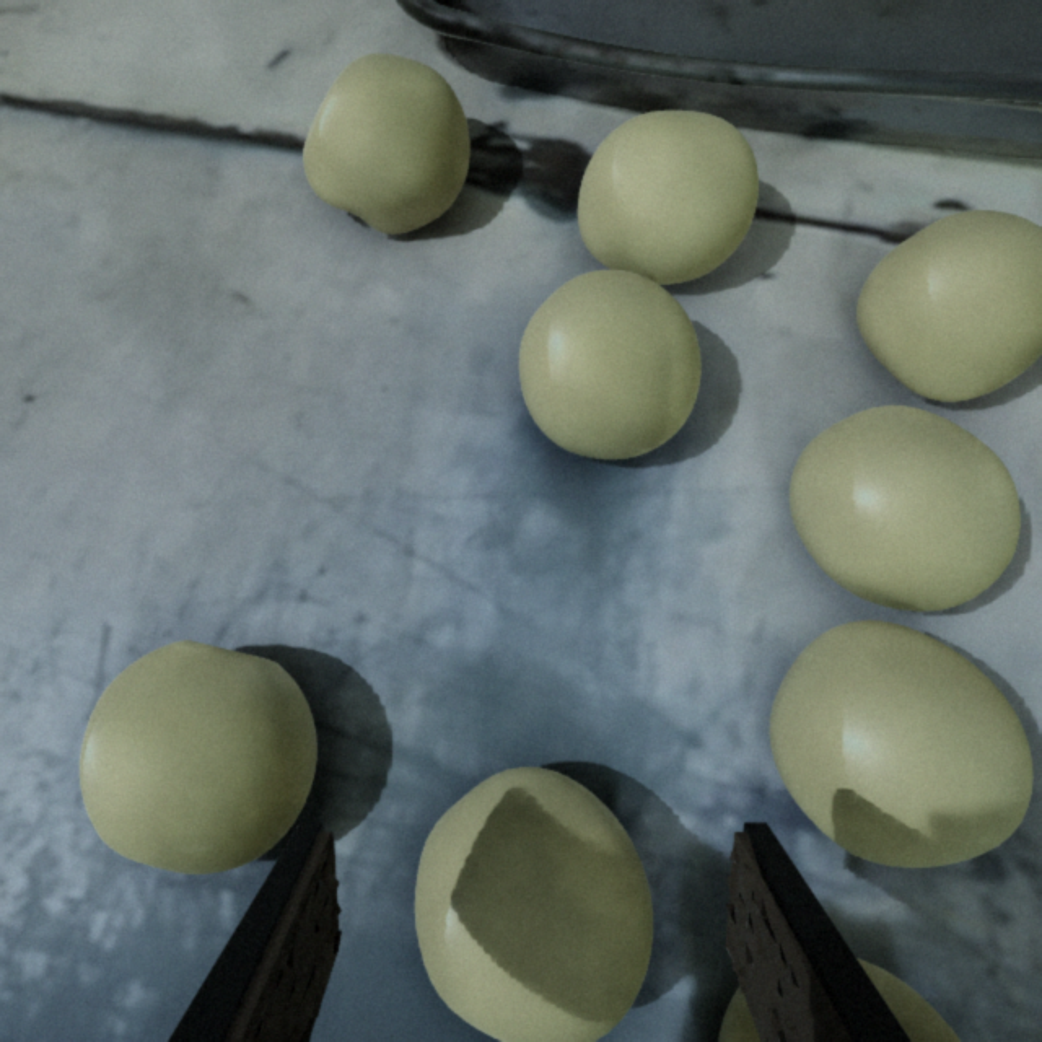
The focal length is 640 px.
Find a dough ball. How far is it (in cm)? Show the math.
Location: (595, 365)
Edge pixels: (610, 270), (610, 458)
Apparent size = 458 - 270 = 188 px
Real size: about 5.7 cm
Depth = focal length * real size / apparent size = 640 * 5.7 / 188 = 19.4 cm
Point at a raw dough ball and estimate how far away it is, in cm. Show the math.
Location: (689, 202)
Edge pixels: (586, 168), (751, 220)
Apparent size = sqrt((751 - 586)^2 + (220 - 168)^2) = 173 px
Real size: about 5.8 cm
Depth = focal length * real size / apparent size = 640 * 5.8 / 173 = 21.5 cm
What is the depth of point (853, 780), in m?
0.154
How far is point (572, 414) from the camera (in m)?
0.190
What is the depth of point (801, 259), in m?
0.237
